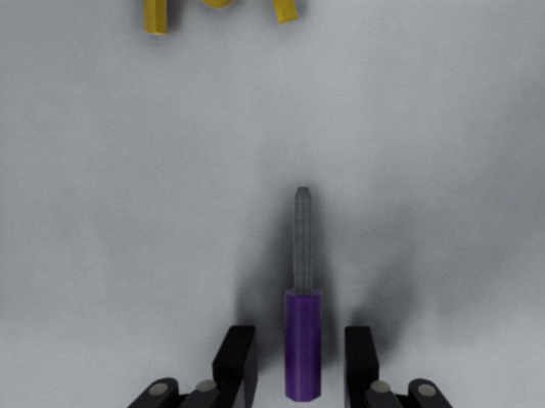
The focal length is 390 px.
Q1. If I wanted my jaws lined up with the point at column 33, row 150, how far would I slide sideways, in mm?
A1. left by 73 millimetres

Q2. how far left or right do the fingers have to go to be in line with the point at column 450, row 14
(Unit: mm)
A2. right by 40 millimetres

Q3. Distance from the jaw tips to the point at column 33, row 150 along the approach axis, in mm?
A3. 7 millimetres

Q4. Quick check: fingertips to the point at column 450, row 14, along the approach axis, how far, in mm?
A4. 11 millimetres

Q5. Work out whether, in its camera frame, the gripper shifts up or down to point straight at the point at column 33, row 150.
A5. up

